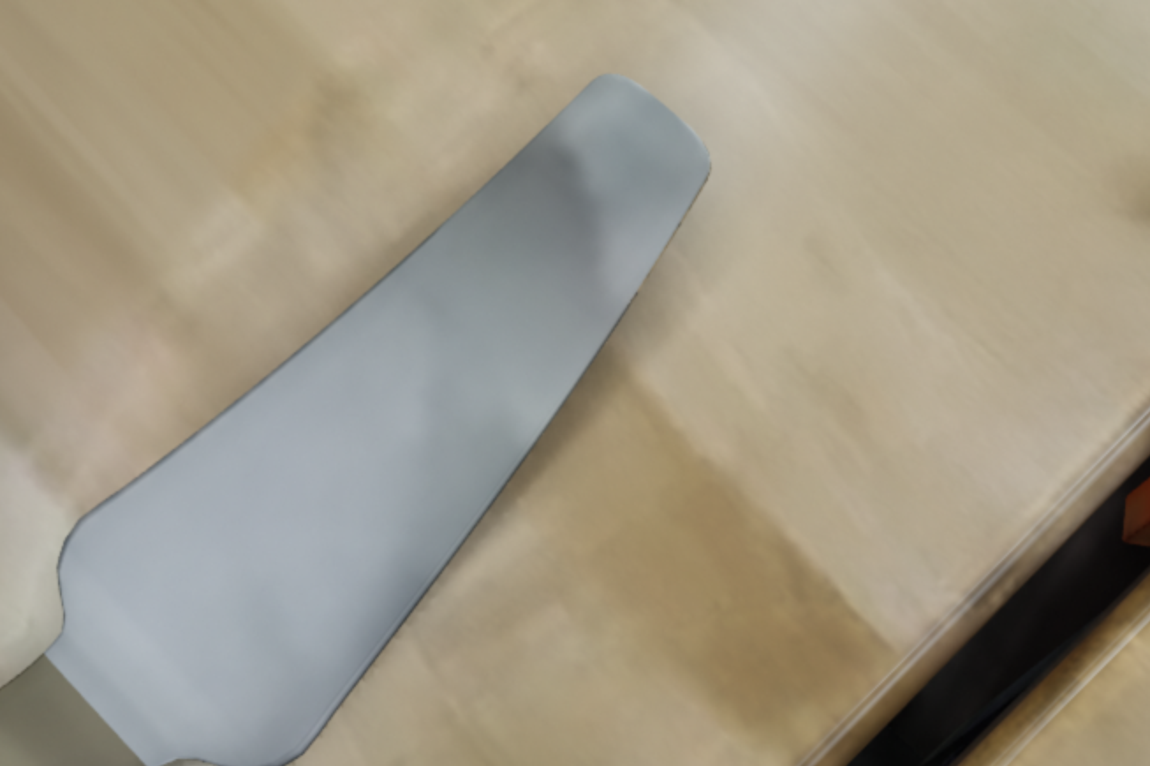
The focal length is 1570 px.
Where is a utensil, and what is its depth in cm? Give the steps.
Pixel: (506, 323)
Opposite edges: (141, 473), (371, 665)
Apparent size = √((371 − 141)² + (665 − 473)²) = 300 px
Real size ≈ 4.8 cm
Depth = focal length × real size / apparent size = 1570 × 4.8 / 300 = 25.1 cm
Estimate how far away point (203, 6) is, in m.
0.274
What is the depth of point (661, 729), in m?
0.231
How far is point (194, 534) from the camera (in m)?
0.240
